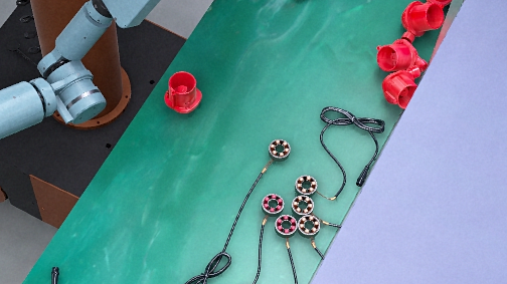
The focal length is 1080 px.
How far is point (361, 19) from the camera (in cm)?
192.1
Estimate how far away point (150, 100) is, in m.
1.828
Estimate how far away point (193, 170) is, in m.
1.773
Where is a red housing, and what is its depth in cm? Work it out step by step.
Location: (392, 55)
Edge pixels: (377, 55), (418, 55)
Apparent span = 418 - 377 = 41 px
Actual span ~ 6.9 cm
Depth = focal length * actual span / apparent span = 1080 * 6.9 / 41 = 181.8 cm
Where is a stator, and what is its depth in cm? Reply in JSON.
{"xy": [306, 178], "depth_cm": 176.2}
